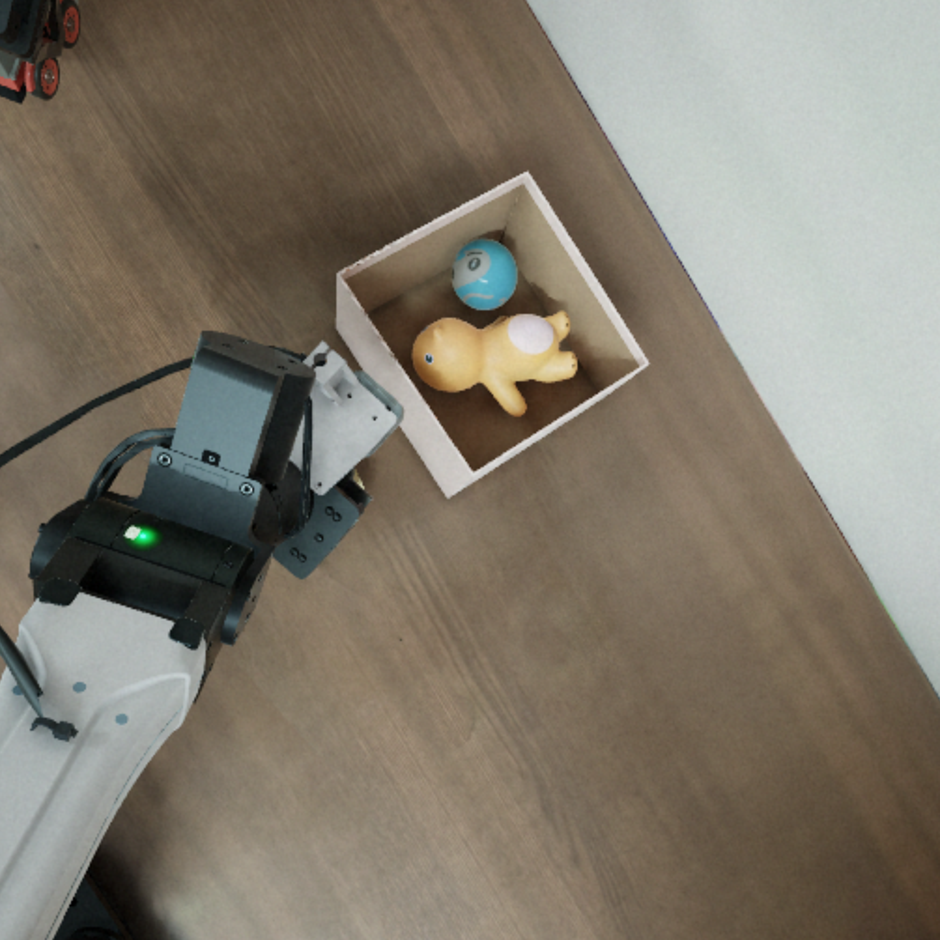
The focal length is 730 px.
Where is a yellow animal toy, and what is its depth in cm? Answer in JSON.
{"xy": [509, 346], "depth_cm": 61.4}
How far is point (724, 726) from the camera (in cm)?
70.5
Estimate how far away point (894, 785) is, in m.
0.742
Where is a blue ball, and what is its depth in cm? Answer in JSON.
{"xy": [483, 279], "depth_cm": 62.8}
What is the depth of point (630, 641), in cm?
69.0
